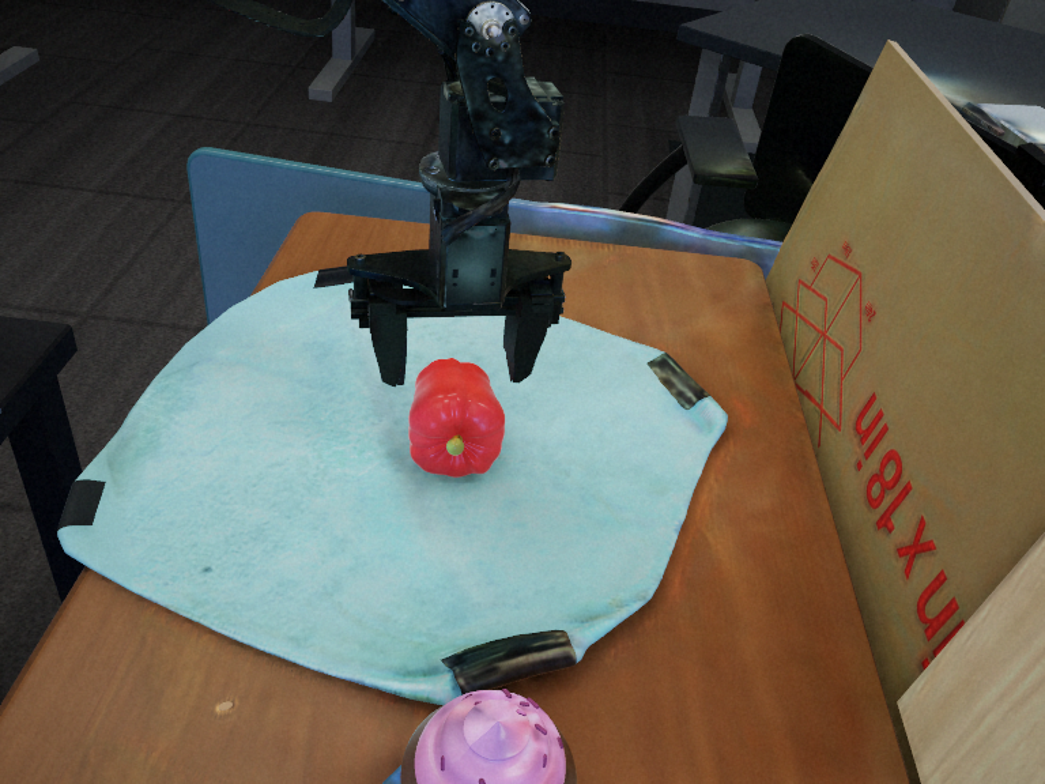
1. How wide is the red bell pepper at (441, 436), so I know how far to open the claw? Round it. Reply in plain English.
The red bell pepper at (441, 436) has a width of 2 in.
